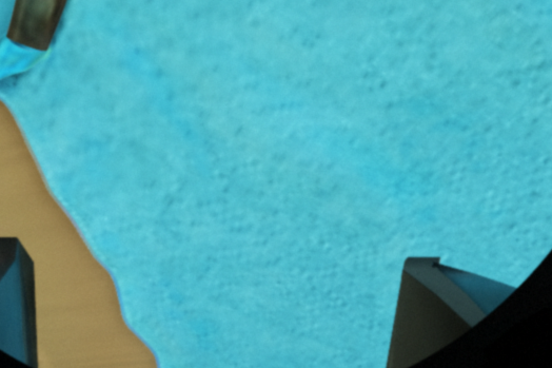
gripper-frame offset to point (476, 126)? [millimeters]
right: 95mm / up: 14mm / forward: 106mm
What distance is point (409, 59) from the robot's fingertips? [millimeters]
135mm
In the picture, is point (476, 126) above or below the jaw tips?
above
